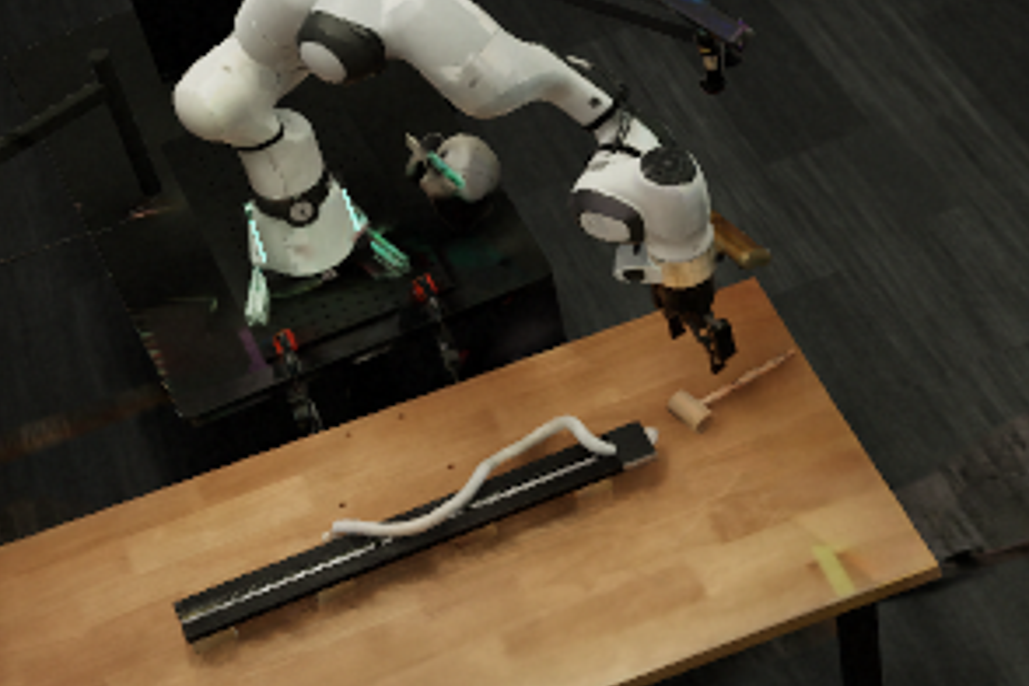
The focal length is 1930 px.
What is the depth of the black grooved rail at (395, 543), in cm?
255.2
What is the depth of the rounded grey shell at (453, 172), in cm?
296.6
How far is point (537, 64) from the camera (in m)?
2.40
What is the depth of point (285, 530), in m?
2.68
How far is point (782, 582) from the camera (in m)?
2.46
